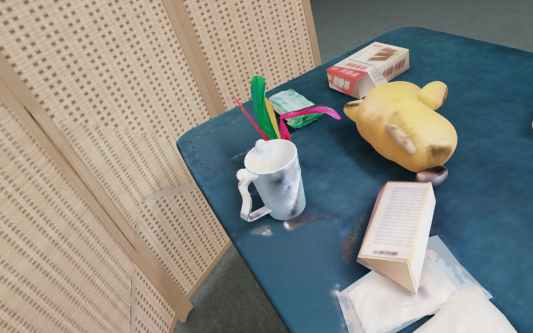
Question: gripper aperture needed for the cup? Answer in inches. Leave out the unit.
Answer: 3.8

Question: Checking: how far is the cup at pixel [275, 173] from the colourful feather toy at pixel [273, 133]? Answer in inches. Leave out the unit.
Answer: 6.0

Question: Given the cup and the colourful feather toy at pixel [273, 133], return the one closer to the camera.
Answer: cup

